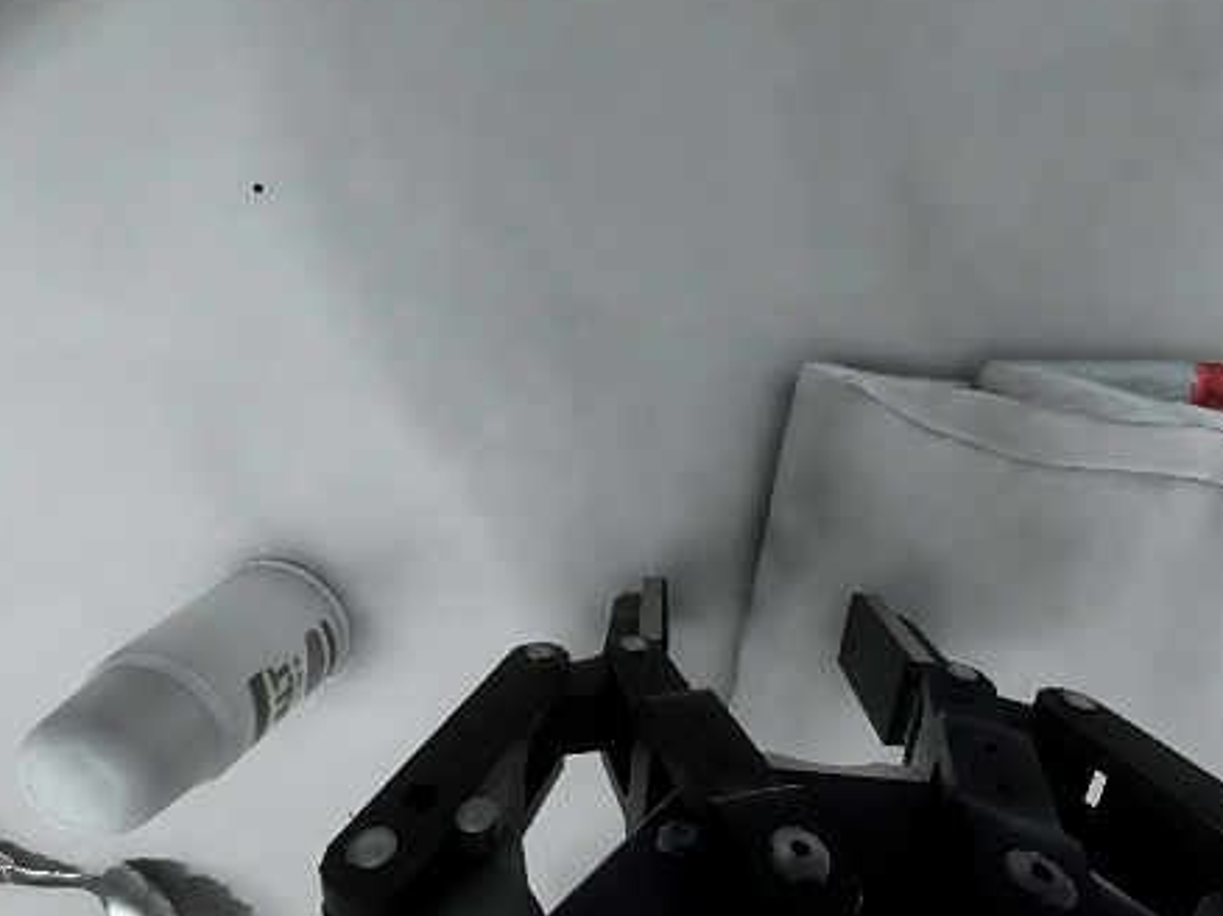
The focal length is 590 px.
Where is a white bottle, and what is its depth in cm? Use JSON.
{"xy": [121, 747], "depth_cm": 11.5}
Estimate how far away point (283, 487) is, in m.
0.17
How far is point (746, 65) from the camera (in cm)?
12.9
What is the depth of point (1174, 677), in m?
0.16
